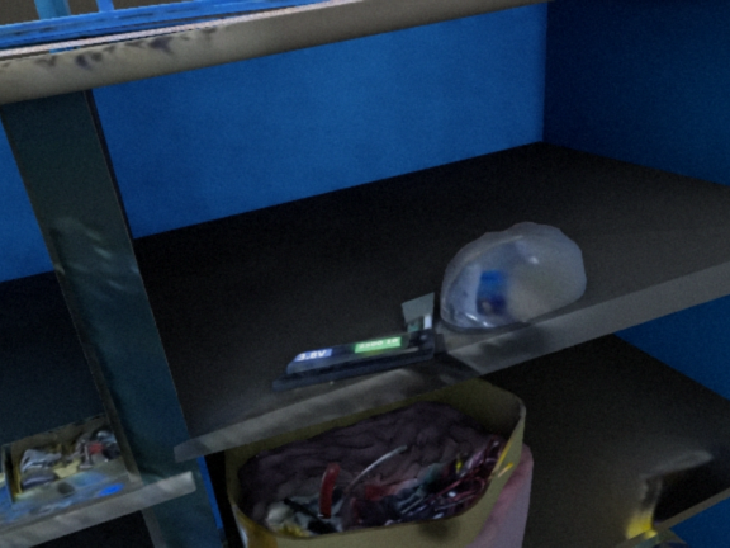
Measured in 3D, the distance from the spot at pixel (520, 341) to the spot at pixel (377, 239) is 12.7 inches.
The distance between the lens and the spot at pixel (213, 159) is 39.5 inches.
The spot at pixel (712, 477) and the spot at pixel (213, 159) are 36.2 inches apart.
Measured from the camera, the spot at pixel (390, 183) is 43.1 inches away.
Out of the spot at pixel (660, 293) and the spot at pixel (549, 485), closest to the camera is the spot at pixel (660, 293).
